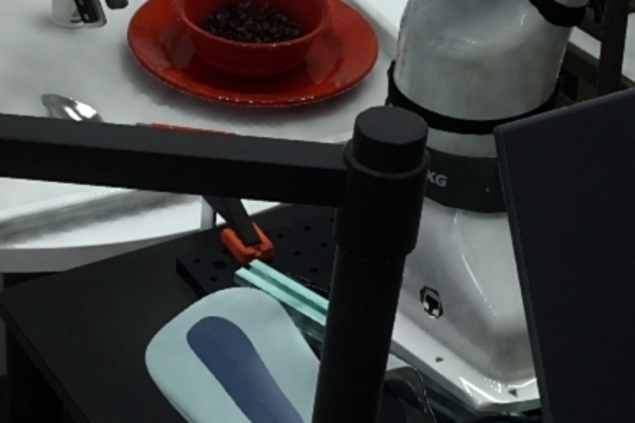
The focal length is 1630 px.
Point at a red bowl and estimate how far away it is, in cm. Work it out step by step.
Pixel: (280, 57)
Opposite edges: (180, 22), (331, 22)
Apparent span = 331 − 180 = 151 px
Physical span ≈ 15.2 cm
Depth = focal length × physical span ÷ apparent span = 1630 × 15.2 ÷ 151 = 164.1 cm
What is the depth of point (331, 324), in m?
0.83
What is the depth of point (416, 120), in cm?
76.6
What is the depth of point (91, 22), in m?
1.50
